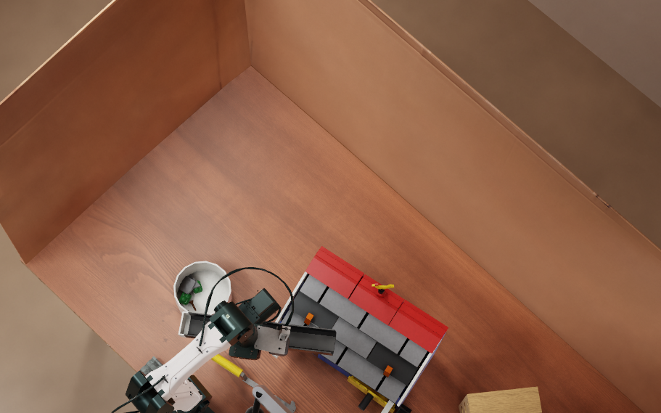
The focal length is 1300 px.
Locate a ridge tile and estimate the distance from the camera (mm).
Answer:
(388, 300), 3029 mm

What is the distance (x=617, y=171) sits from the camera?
13.990 feet

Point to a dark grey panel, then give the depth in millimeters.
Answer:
[379,352], 3049 millimeters

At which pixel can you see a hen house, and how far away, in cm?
(422, 339), 301.5 cm

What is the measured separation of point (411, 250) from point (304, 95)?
0.485 meters

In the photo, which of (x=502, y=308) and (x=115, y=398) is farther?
(x=115, y=398)

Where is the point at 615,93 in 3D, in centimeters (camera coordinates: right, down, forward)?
(95.5, -37.7, 435.8)

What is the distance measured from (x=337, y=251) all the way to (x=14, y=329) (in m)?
1.227

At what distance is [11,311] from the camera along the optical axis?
4.017 metres

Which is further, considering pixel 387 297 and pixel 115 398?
pixel 115 398

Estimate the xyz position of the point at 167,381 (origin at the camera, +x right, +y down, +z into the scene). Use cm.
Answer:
(-34.0, 36.4, 270.1)

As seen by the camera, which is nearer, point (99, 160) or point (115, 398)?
point (99, 160)

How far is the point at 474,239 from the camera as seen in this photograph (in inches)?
126.95

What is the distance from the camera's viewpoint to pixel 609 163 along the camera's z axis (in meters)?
4.272

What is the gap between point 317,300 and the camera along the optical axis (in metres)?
3.066

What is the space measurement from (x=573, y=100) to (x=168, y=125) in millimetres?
1576

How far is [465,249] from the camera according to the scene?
10.899ft

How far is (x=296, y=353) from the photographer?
3.234 metres

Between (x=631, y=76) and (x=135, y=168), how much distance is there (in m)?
1.823

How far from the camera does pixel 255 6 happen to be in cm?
316.9
